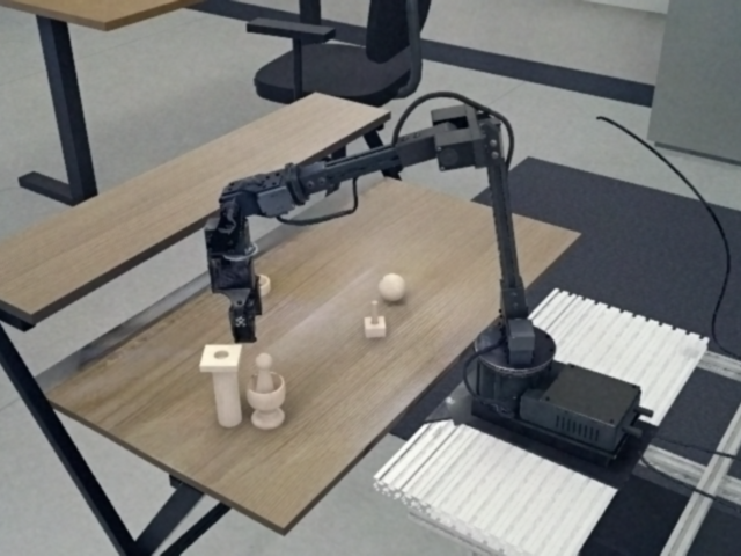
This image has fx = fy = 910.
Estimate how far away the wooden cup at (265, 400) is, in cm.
108.7
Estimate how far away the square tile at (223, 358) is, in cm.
107.3
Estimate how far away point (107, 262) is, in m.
1.204
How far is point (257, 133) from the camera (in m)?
1.577
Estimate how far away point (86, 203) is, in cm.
135.0
